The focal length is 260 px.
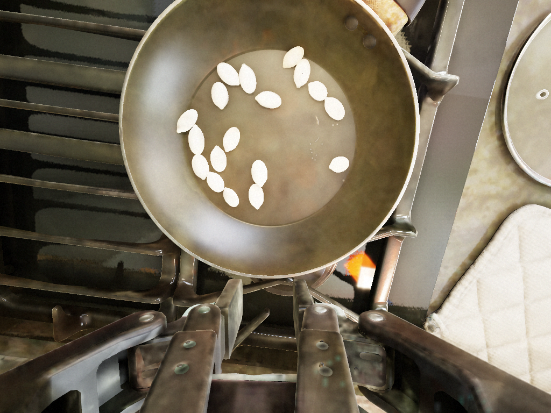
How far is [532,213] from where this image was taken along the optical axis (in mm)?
274

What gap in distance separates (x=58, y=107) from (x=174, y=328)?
22.1 cm

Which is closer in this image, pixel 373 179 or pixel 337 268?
pixel 373 179

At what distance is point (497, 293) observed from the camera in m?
0.294

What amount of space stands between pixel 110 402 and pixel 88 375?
0.020 metres

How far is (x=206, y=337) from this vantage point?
6.9 centimetres

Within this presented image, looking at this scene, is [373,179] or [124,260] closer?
[373,179]

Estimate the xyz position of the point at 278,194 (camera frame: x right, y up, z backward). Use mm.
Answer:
(3, 10, -220)

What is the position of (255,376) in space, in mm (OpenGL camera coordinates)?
(-5, -43, -65)

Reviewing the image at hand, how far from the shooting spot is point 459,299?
297 mm

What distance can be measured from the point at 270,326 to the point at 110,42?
1.145 ft

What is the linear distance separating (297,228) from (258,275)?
53 mm

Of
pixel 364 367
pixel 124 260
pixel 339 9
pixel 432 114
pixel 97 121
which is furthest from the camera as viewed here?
pixel 124 260

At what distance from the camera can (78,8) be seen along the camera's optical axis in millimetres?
243

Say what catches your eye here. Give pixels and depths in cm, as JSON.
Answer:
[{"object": "frying pan", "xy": [295, 230], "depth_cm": 22.2}, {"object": "stove grate", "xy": [9, 302], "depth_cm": 28.2}, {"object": "pumpkin seed", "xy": [256, 176], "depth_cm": 21.3}]

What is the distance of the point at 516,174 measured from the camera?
27.5 centimetres

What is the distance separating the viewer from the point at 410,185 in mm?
249

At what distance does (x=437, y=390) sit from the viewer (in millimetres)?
66
